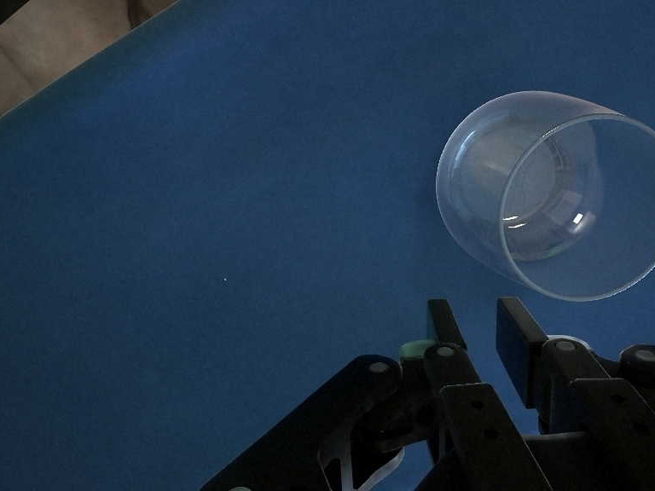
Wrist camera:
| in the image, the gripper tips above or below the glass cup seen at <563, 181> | Below |
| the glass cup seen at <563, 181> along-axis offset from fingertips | 11.2 cm |
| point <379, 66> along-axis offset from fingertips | 12.1 cm |
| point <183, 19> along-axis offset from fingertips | 12.3 cm |
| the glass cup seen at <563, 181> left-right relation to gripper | Right |
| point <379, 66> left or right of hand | Left |
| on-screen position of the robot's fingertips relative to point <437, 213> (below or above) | Below |
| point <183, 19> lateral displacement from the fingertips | Left by 13.5 cm |
